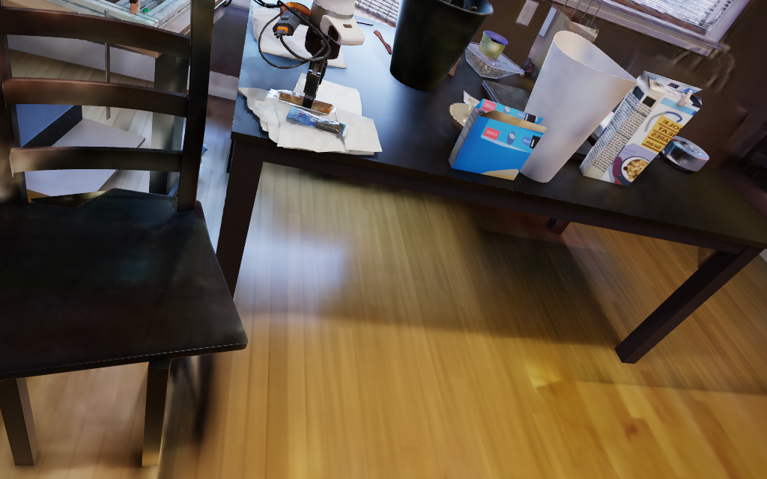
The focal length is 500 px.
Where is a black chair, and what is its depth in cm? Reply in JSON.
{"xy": [112, 252], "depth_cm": 110.8}
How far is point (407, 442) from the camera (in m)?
1.514
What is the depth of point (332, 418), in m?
1.492
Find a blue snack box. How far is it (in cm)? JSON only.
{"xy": [499, 153], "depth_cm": 124.4}
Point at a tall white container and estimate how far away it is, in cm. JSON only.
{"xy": [586, 94], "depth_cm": 116.4}
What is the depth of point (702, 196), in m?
1.686
